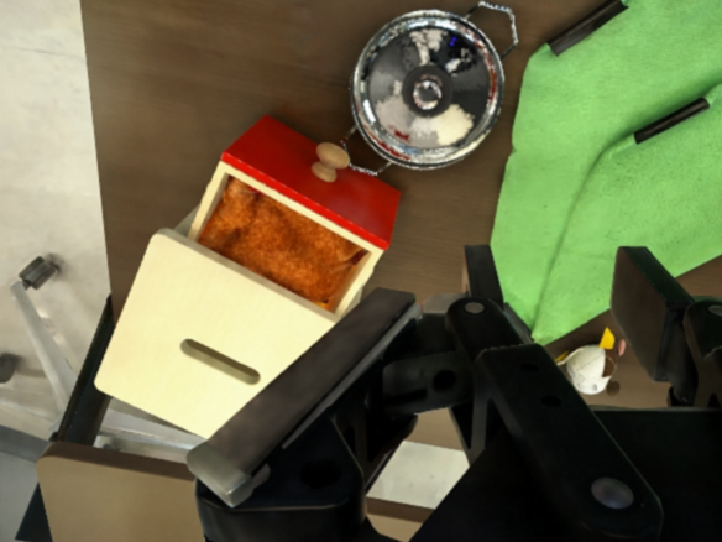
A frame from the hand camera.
How far must the end effector travel sideways and vertically to aim directly at the wooden box @ 198,354? Measure in inches.
Answer: 7.7 inches to the left; 6.0 inches down.
How far must the end effector travel sideways and vertically to aim directly at the steel pot lid @ 424,107? Measure in inches.
Answer: 1.5 inches to the left; 0.5 inches up.
If I wanted my jaws lined up with the steel pot @ 406,162, how far would I slide sideways? Measure in inches.
Answer: 2.0 inches to the left.
What is the distance between the camera and the wooden box @ 198,354? Measure in inches.
Answer: 15.8 inches.
